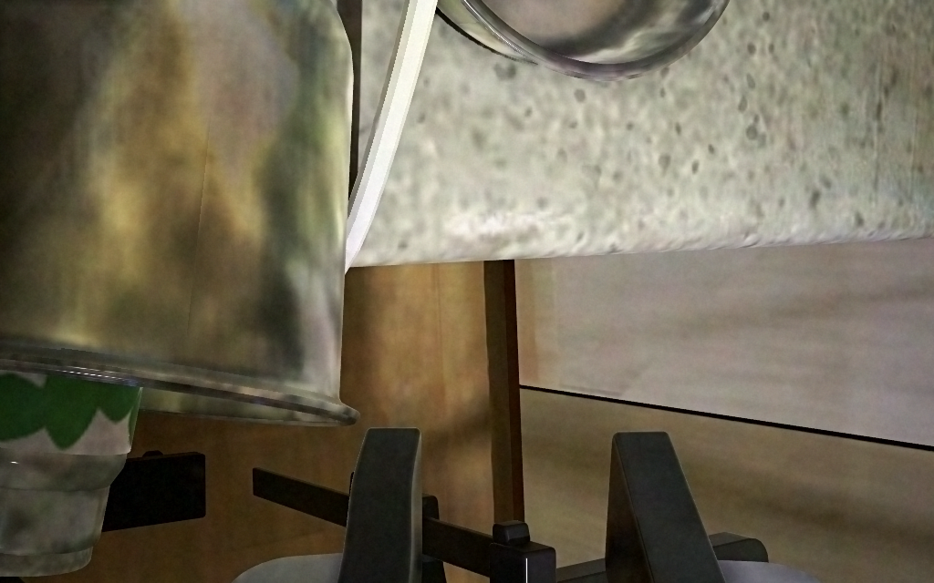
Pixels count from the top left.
Operator: As viewed from the wrist camera, by how much is the point at <412, 108> above or below the gripper's line?
1: down 1.1 in
2: up 1.1 in
Robot: 2
Operator: Is the point at <412, 108> to the gripper's left or to its right?
1: left
2: right
Robot: 1
Operator: Should you shift left or right to be lined up with the point at <64, 288>?
1: left
2: right
Robot: 1
Operator: In the direction the gripper is pointing, how far off is the point at <412, 108>?
1: 3.5 in
2: 2.0 in
3: 1.1 in
4: 6.2 in
Robot: 4
Operator: Which way, and how far, should the hand shift sideways to be centered on the point at <912, 117>?
1: left 6.6 in
2: right 6.6 in
Robot: 2
Operator: Going 20 in along the direction the fingers point: short of the point at <912, 117> still?
1: Yes
2: No
Robot: 2
